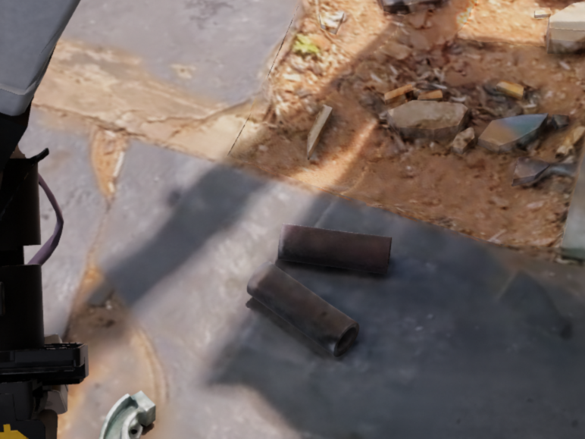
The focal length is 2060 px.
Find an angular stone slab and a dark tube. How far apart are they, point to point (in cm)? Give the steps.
Angular stone slab: at (499, 139), depth ≈ 159.7 cm
Dark tube: at (343, 253), depth ≈ 145.3 cm
Difference in the image plane ≈ 14.3 cm
Depth difference = 159.7 - 145.3 = 14.4 cm
Straight-line distance = sqrt(difference in the image plane^2 + depth difference^2) = sqrt(14.3^2 + 14.4^2) = 20.3 cm
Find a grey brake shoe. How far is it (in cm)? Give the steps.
Position in the image: (125, 409)
Edges: (112, 407), (141, 433)
Apparent size = sqrt((141 - 112)^2 + (433 - 407)^2) = 39 px
True size ≈ 2.5 cm
Depth = focal length * true size / apparent size = 2060 * 2.5 / 39 = 132.1 cm
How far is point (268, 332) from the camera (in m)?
1.426
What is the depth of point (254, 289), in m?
1.429
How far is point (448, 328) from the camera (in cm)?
144.0
